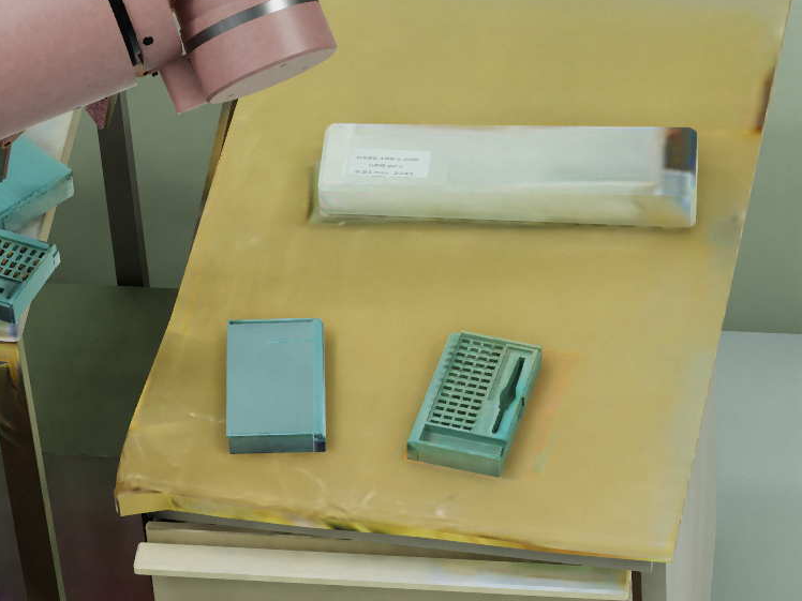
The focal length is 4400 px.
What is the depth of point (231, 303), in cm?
331.1
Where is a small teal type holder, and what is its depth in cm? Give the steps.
Location: (494, 369)
Endpoints: (430, 386), (521, 420)
Span in pixels = √((521 - 430)² + (420 - 386)²) = 97 px
True span ≈ 7.1 cm
Depth = focal length × true span / span in pixels = 4400 × 7.1 / 97 = 322.1 cm
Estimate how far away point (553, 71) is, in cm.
349.3
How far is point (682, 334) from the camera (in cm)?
326.7
